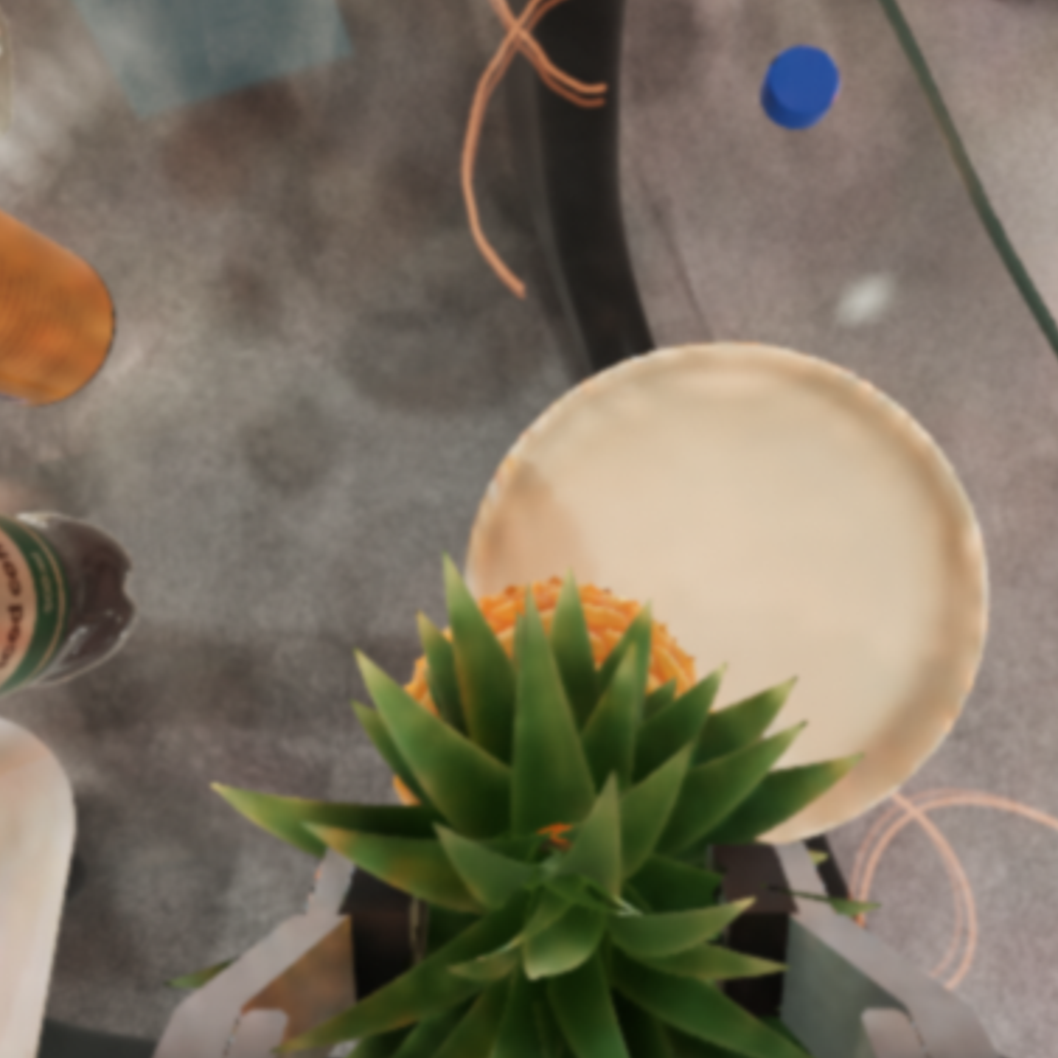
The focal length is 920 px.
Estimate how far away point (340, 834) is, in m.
0.12
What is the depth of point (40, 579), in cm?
29.3
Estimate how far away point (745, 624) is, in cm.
36.4
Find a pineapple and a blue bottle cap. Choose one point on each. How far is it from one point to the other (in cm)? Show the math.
Pineapple: pixel (576, 952), depth: about 11.0 cm
Blue bottle cap: pixel (798, 79), depth: about 36.9 cm
Gap in the image plane: about 23.9 cm
Depth gap = 36.9 - 11.0 = 25.9 cm
Distance = sqrt(gap in the image plane^2 + depth gap^2) = sqrt(23.9^2 + 25.9^2) = 35.2 cm
